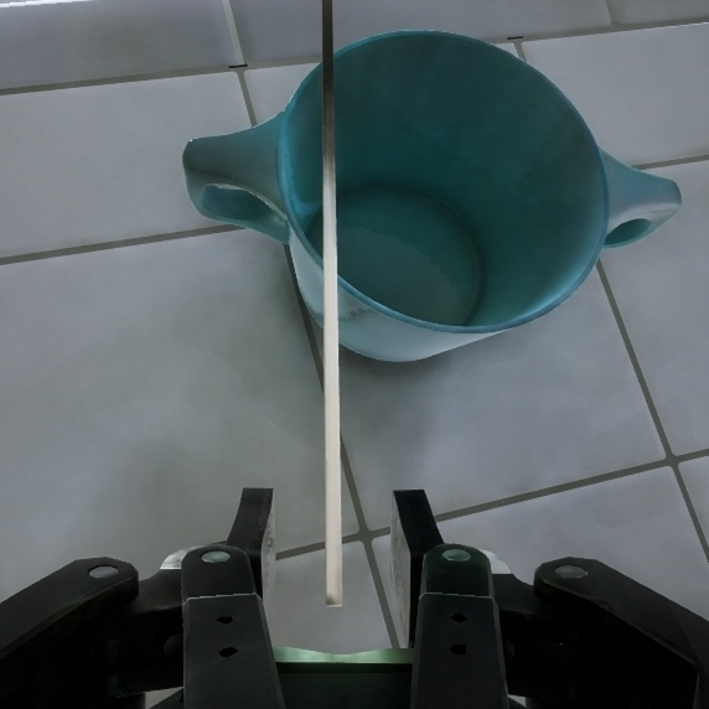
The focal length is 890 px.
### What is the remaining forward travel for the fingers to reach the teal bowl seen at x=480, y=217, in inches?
4.7 inches

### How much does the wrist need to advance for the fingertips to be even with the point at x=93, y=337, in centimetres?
8.7 centimetres

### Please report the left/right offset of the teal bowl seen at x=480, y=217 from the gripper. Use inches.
right by 2.1 inches

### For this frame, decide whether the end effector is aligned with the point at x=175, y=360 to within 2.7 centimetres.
no

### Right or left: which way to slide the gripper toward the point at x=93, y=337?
left

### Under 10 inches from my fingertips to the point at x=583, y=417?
yes

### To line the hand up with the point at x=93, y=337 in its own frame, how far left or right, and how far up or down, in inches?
left by 2.9 inches, then up by 1.1 inches

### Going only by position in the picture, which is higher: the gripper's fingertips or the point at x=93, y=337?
the point at x=93, y=337

